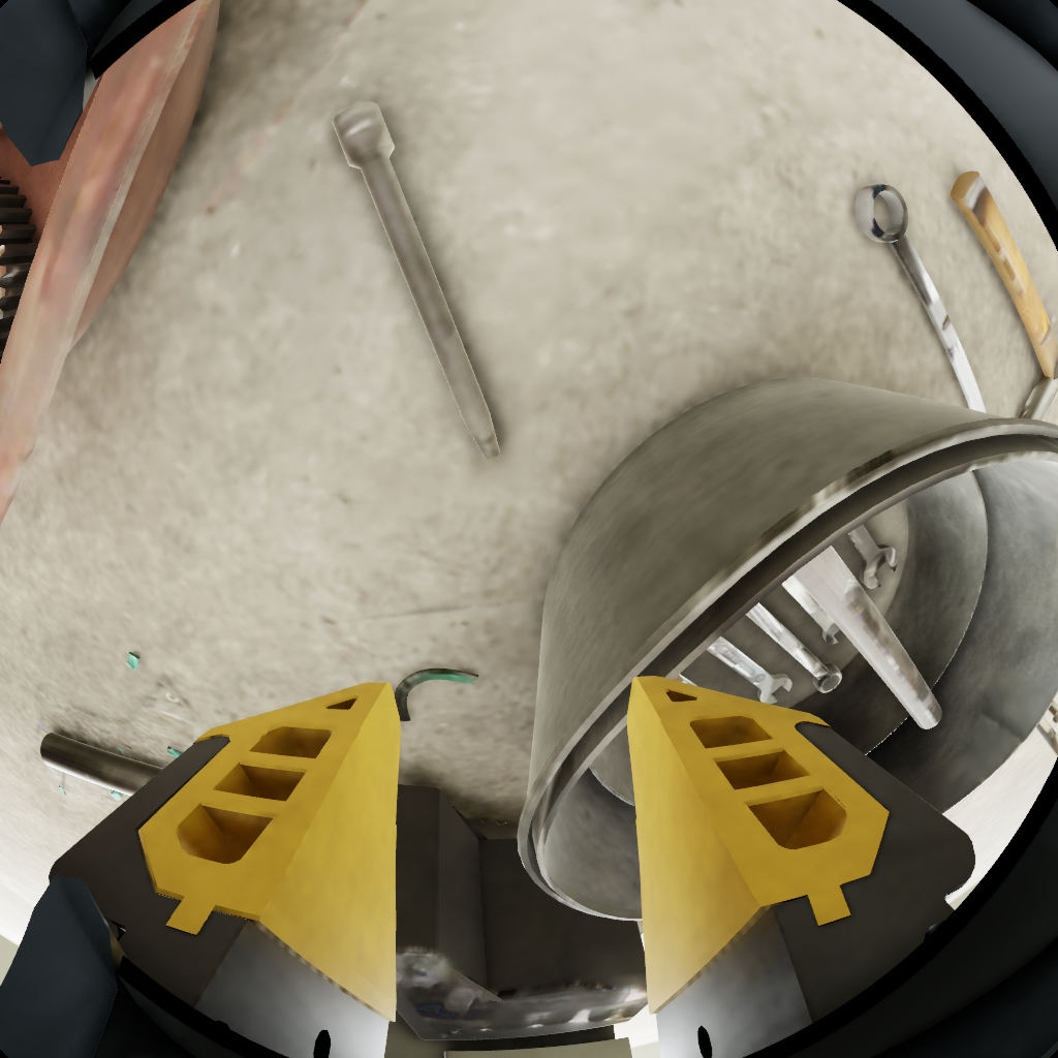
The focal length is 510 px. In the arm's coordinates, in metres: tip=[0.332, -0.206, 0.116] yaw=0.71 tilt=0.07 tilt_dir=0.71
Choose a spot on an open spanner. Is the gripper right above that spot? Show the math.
Open spanner: at (755, 677)
Going straight down, the gripper lands at: (486, 440)
Offset right in the image ~ 0.181 m
Offset up in the image ~ -0.174 m
Image right, in the arm's axes = (cos(yaw), sin(yaw)) = (cos(0.71), sin(0.71)) = (0.758, 0.652)
Image up, in the arm's axes = (-sin(yaw), cos(yaw)) = (-0.652, 0.758)
Move = offset right * image right + offset up * image up = 0.181 * (0.758, 0.652) + (-0.174) * (-0.652, 0.758) = (0.251, -0.014) m
Goal = tip + move = (0.332, -0.206) + (0.251, -0.014) = (0.583, -0.220) m
Length of the move = sqrt(0.251**2 + (-0.014)**2) = 0.251 m
Lined up (within 0.02 m)? 0.251 >= 0.02, so no
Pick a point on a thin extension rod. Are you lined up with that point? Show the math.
Thin extension rod: at (351, 126)
Going straight down, the gripper lands at: (486, 440)
Offset right in the image ~ -0.053 m
Offset up in the image ~ 0.147 m
Image right, in the arm's axes = (cos(yaw), sin(yaw)) = (cos(0.71), sin(0.71)) = (0.758, 0.652)
Image up, in the arm's axes = (-sin(yaw), cos(yaw)) = (-0.652, 0.758)
Move = offset right * image right + offset up * image up = -0.053 * (0.758, 0.652) + 0.147 * (-0.652, 0.758) = (-0.136, 0.077) m
Goal = tip + move = (0.332, -0.206) + (-0.136, 0.077) = (0.196, -0.129) m
Length of the move = sqrt((-0.136)**2 + 0.077**2) = 0.156 m
Lined up (within 0.02 m)? 0.156 >= 0.02, so no
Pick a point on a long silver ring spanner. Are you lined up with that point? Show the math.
Long silver ring spanner: at (902, 251)
Going straight down, the gripper lands at: (486, 440)
Offset right in the image ~ 0.234 m
Offset up in the image ~ 0.116 m
Image right, in the arm's axes = (cos(yaw), sin(yaw)) = (cos(0.71), sin(0.71)) = (0.758, 0.652)
Image up, in the arm's axes = (-sin(yaw), cos(yaw)) = (-0.652, 0.758)
Move = offset right * image right + offset up * image up = 0.234 * (0.758, 0.652) + 0.116 * (-0.652, 0.758) = (0.102, 0.240) m
Goal = tip + move = (0.332, -0.206) + (0.102, 0.240) = (0.434, 0.034) m
Length of the move = sqrt(0.102**2 + 0.240**2) = 0.261 m
Lined up (within 0.02 m)? 0.261 >= 0.02, so no
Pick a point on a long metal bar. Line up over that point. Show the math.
Long metal bar: at (822, 569)
Going straight down, the gripper lands at: (486, 440)
Offset right in the image ~ 0.136 m
Offset up in the image ~ -0.031 m
Image right, in the arm's axes = (cos(yaw), sin(yaw)) = (cos(0.71), sin(0.71)) = (0.758, 0.652)
Image up, in the arm's axes = (-sin(yaw), cos(yaw)) = (-0.652, 0.758)
Move = offset right * image right + offset up * image up = 0.136 * (0.758, 0.652) + (-0.031) * (-0.652, 0.758) = (0.123, 0.065) m
Goal = tip + move = (0.332, -0.206) + (0.123, 0.065) = (0.455, -0.141) m
Length of the move = sqrt(0.123**2 + 0.065**2) = 0.139 m
Lined up before the move (within 0.02 m)? 0.139 >= 0.02, so no
